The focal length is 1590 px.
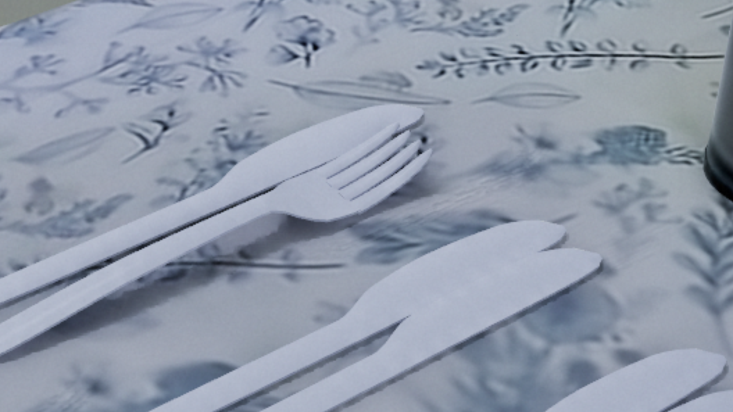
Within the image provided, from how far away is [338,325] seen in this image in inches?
18.14

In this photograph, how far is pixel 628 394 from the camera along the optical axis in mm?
436

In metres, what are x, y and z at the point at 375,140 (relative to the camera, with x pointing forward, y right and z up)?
(0.520, 0.003, 0.021)

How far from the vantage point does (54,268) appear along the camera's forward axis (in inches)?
18.99

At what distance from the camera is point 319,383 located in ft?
1.454

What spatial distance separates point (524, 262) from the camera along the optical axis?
1.575 ft

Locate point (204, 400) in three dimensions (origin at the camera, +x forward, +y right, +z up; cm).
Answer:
(43.9, -4.4, -5.4)

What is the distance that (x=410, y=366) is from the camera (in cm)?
44.8

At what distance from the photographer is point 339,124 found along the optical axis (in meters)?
0.535

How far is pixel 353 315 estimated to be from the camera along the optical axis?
46.4 cm

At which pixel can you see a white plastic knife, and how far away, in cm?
(429,287), 47.2 cm
